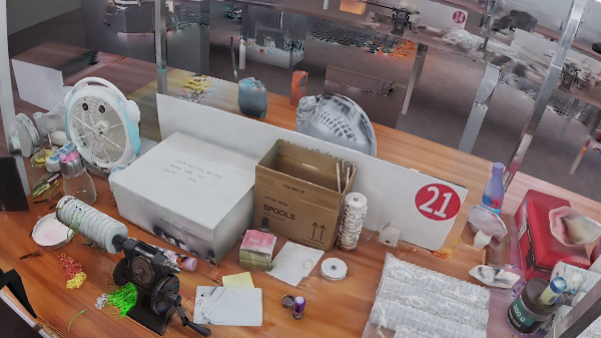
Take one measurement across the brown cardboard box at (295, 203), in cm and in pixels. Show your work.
True size ≈ 21.1 cm
Opposite edges: (284, 237), (313, 150)
Apparent size = √((313 - 284)² + (237 - 150)²) = 92 px
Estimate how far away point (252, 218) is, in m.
0.917
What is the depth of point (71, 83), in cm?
139.0
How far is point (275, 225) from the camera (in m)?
0.881
